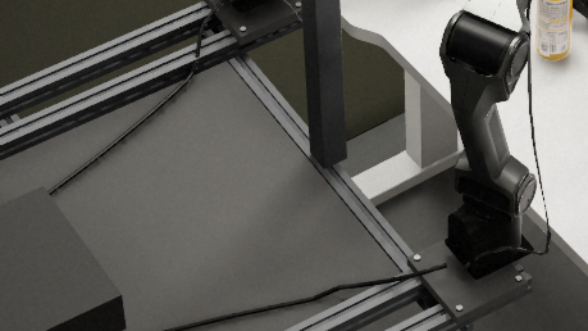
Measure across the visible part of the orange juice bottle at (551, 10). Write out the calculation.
Actual size ≈ 5.3 cm
Edges: (535, 10), (572, 10)
Apparent size = 572 − 535 = 37 px
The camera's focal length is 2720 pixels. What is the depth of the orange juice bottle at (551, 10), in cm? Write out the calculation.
Distance = focal length × actual size / apparent size = 2720 × 5.3 / 37 = 389.6 cm
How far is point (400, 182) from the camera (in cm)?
476.8
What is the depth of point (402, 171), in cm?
478.7
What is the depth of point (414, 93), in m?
4.681
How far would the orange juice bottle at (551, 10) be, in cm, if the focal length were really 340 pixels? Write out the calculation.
Distance = focal length × actual size / apparent size = 340 × 5.3 / 37 = 48.7 cm
